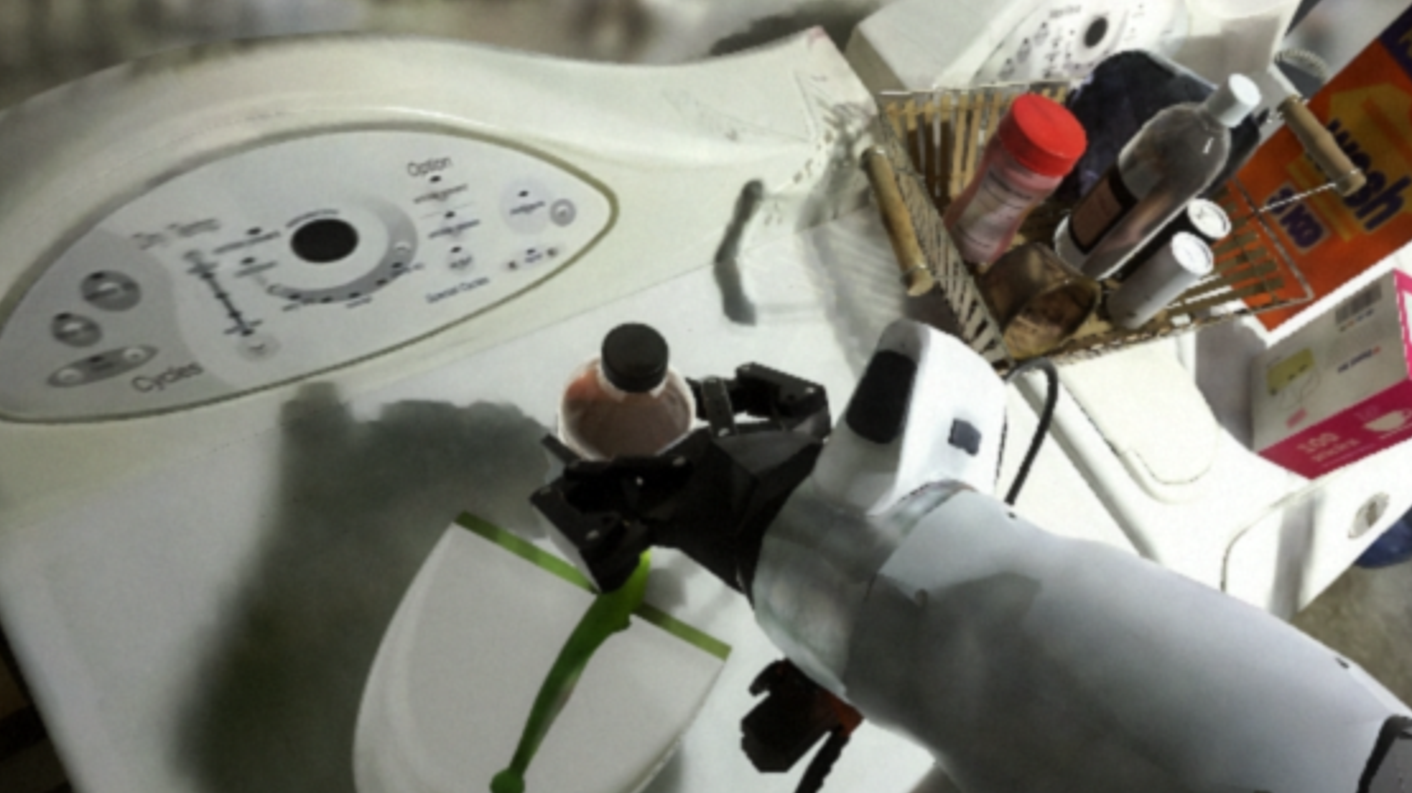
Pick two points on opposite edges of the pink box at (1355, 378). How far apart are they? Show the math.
Physical size ≈ 13.3 cm
Edges: (1327, 311), (1384, 448)
Size in the image = √((1384 - 1327)² + (448 - 311)²) = 148 px
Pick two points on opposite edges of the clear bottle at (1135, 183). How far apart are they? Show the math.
Physical size ≈ 6.8 cm
Edges: (1112, 160), (1170, 219)
Size in the image = √((1170 - 1112)² + (219 - 160)²) = 83 px
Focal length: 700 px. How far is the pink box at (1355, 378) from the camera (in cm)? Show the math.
Distance = focal length · physical size / size in the image = 700 · 13.3 / 148 = 62.9 cm
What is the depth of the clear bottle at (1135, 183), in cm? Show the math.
Distance = focal length · physical size / size in the image = 700 · 6.8 / 83 = 57.3 cm
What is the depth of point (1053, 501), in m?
0.601
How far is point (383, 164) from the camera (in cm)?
39.8
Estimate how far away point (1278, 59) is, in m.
1.011
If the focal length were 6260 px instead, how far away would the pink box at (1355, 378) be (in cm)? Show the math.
Distance = focal length · physical size / size in the image = 6260 · 13.3 / 148 = 562.6 cm
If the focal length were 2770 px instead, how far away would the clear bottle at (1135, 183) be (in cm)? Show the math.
Distance = focal length · physical size / size in the image = 2770 · 6.8 / 83 = 226.9 cm
